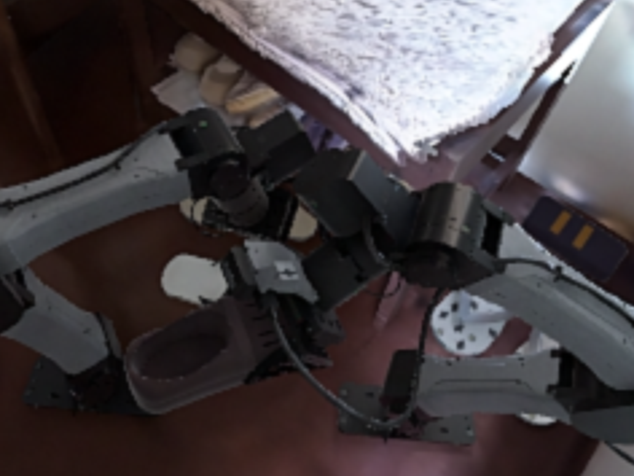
**Question:** Which is closest to the camera between point (471, 208) and point (326, 111)?
**Answer:** Point (471, 208)

**Question:** What depth would a depth sensor at the camera report for point (425, 410) in m?
**Answer:** Around 0.740m

**Question:** Tell me the distance from the viewpoint to point (522, 246). Use m.
**Answer:** Around 0.481m

**Question:** What's the range from the camera to point (12, 232) in m?
**Answer:** Around 0.463m

**Question:** Estimate the distance between the camera and point (458, 393). Use m.
**Answer:** Around 0.690m

**Question:** how far point (159, 160) from point (522, 246)
Use m.
**Answer:** Around 0.332m

**Question:** How far does point (159, 160) lie from the point of view of this shot in m?
**Answer:** Around 0.509m

**Question:** Find the real distance, not the image one, between point (458, 393) and point (326, 111). Use m.
**Answer:** Around 0.367m

